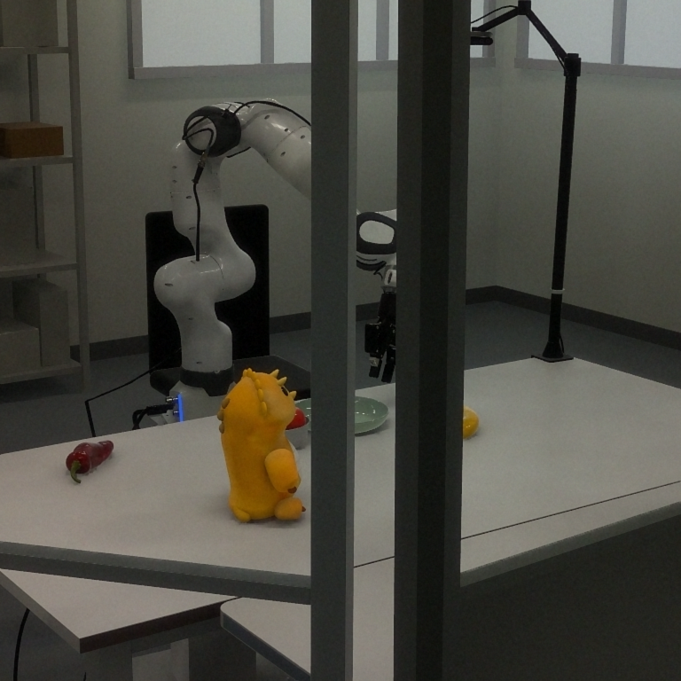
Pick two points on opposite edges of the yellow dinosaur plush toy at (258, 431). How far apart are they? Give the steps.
Real span ~ 23.7 cm
Opposite edges: (253, 371), (266, 517)
Span in the image = sqrt((266 - 253)**2 + (517 - 371)**2) = 147 px
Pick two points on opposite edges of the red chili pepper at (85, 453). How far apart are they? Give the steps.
Real span ~ 5.1 cm
Opposite edges: (78, 445), (97, 466)
Span in the image = sqrt((97 - 78)**2 + (466 - 445)**2) = 28 px
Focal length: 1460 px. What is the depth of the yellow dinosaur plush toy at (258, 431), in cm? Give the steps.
Depth = focal length * real span / span in the image = 1460 * 23.7 / 147 = 235.4 cm
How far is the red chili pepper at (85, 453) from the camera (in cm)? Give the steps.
Depth = focal length * real span / span in the image = 1460 * 5.1 / 28 = 265.9 cm
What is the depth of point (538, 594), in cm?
142.4
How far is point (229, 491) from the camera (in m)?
2.505
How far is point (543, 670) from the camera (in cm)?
145.0
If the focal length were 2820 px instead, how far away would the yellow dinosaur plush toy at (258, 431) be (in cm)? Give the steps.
Depth = focal length * real span / span in the image = 2820 * 23.7 / 147 = 454.7 cm
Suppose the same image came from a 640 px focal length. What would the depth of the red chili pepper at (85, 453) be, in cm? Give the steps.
Depth = focal length * real span / span in the image = 640 * 5.1 / 28 = 116.6 cm
